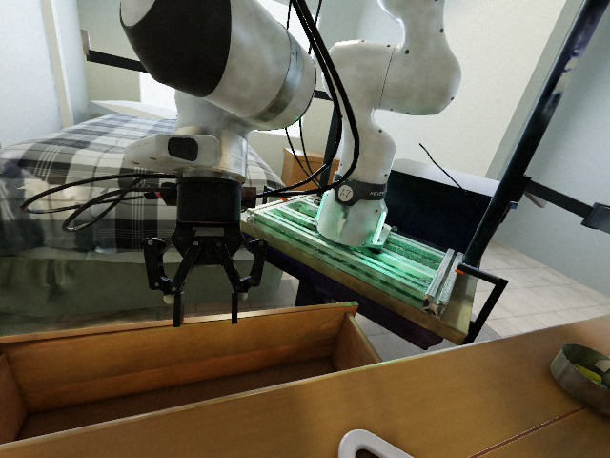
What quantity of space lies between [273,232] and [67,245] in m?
0.887

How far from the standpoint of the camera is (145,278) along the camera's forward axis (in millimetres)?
1267

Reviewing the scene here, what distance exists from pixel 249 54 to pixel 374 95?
0.343 meters

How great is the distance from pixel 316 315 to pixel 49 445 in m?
0.368

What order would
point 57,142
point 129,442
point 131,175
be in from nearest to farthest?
point 129,442 < point 131,175 < point 57,142

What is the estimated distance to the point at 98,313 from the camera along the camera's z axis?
4.264 feet

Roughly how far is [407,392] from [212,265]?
23.8 cm

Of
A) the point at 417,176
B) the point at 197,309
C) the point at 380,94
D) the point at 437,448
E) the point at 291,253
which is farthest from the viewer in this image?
the point at 197,309

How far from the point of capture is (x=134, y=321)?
1.298 metres

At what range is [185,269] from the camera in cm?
30.5

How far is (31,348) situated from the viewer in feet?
1.074

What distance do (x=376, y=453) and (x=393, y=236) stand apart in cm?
57.8

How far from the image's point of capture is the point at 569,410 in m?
0.243

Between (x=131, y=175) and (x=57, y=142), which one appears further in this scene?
(x=57, y=142)

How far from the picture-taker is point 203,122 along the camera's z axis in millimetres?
291

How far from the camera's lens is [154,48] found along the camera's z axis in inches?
7.39

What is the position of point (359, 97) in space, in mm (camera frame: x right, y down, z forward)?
(101, -242, 493)

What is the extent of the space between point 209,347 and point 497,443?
37.4 cm

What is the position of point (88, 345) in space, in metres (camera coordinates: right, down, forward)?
(-0.286, 0.154, 0.351)

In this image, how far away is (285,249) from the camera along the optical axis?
0.665 m

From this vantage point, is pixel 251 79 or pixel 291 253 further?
pixel 291 253

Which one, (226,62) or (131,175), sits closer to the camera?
(226,62)

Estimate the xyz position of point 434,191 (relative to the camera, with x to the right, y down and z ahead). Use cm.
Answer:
(37.3, -10.9, 77.1)
